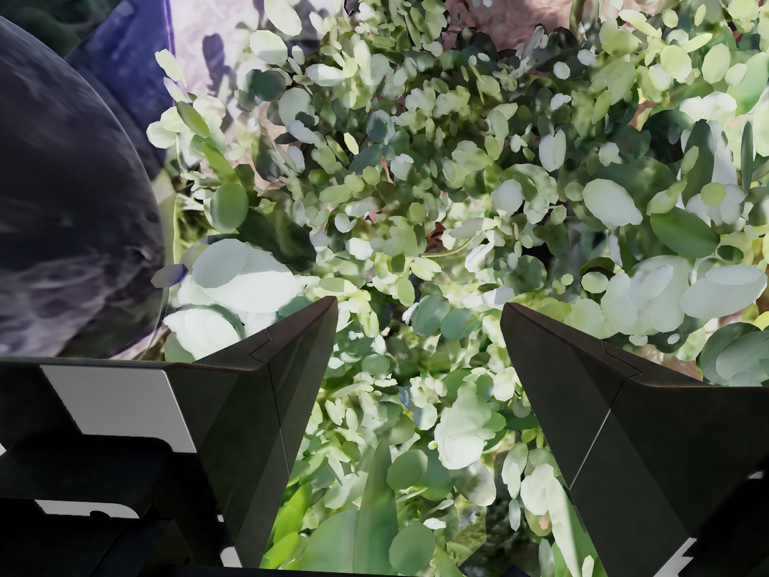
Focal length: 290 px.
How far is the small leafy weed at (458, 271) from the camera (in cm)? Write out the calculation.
True size ≈ 7.7 cm
Edge pixels: (400, 322), (524, 214)
Size in pixels = √((524 − 400)² + (322 − 214)²) = 164 px
Distance = focal length × true size ÷ size in pixels = 290 × 7.7 ÷ 164 = 13.6 cm
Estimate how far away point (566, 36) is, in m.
0.172
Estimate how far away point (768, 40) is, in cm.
12.7
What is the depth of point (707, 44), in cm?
15.1
